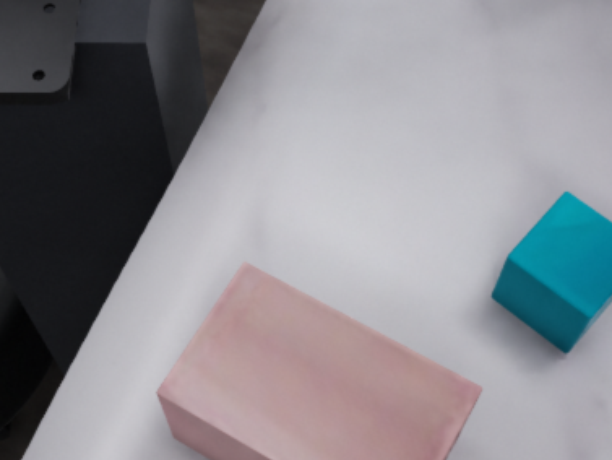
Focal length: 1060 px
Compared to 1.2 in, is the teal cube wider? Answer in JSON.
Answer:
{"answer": true}
